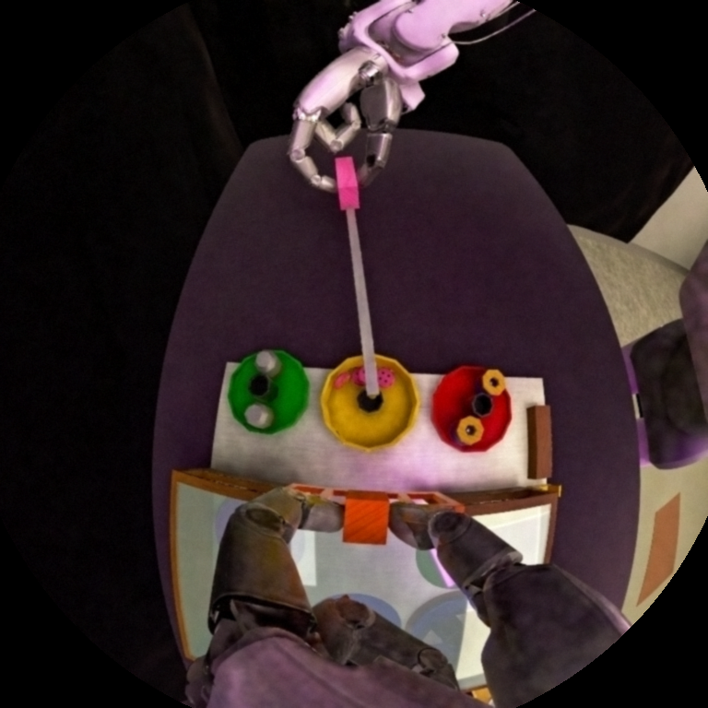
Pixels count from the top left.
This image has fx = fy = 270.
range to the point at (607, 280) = 43.9 inches
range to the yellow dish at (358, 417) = 8.4 inches
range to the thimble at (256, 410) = 7.7 inches
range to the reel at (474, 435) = 7.2 inches
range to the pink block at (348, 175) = 8.6 inches
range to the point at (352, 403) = 8.6 inches
